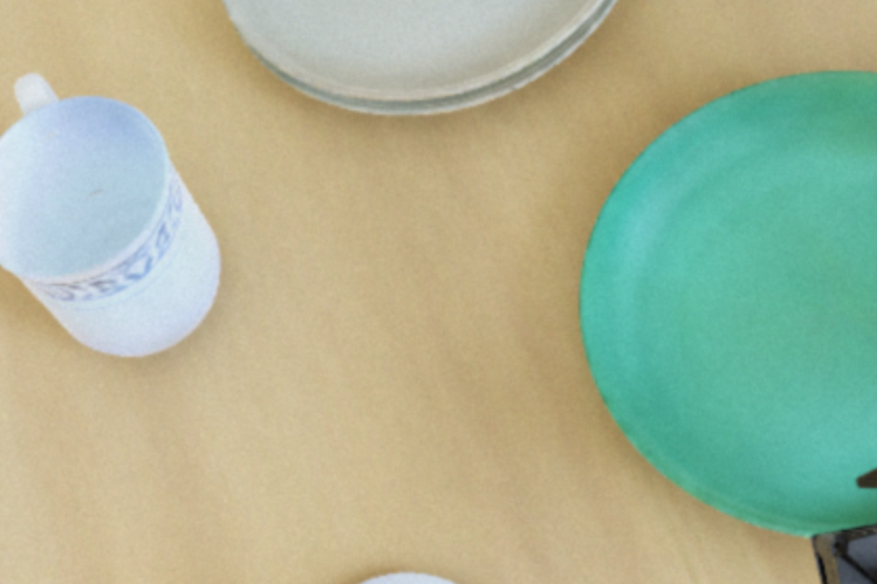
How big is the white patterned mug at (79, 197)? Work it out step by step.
Actual span ≈ 11.7 cm
Edge pixels: (9, 129), (204, 318)
Apparent span = √((204 - 9)² + (318 - 129)²) = 272 px
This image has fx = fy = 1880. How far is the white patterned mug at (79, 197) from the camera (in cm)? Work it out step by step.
Distance from the camera = focal length × actual span / apparent span = 1880 × 11.7 / 272 = 80.9 cm
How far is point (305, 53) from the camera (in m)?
0.856
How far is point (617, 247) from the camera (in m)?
0.774
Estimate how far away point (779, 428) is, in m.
0.734
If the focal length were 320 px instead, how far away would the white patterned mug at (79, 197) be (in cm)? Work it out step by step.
Distance from the camera = focal length × actual span / apparent span = 320 × 11.7 / 272 = 13.8 cm
